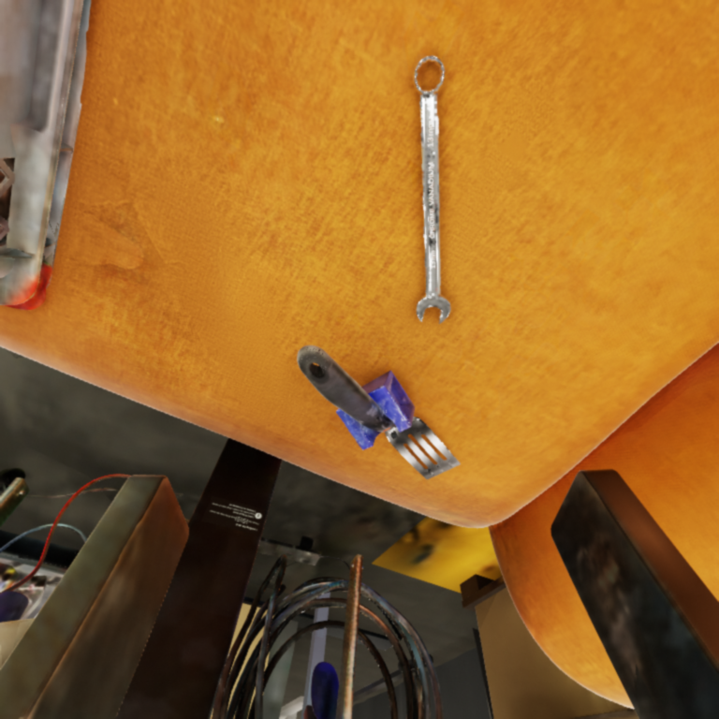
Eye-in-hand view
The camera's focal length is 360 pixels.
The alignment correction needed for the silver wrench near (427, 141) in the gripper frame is 0.040 metres to the right and 0.067 metres up.
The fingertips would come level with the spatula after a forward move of 0.155 metres.
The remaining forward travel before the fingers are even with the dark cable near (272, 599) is 0.093 metres.
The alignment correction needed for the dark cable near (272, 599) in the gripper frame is 0.079 metres to the left and 0.274 metres down.
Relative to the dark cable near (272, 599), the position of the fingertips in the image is higher.
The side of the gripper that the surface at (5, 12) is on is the left.
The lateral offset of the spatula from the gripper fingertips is 0.003 metres to the left.
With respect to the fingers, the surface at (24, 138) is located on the left.
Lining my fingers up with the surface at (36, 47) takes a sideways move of 0.179 metres to the left.
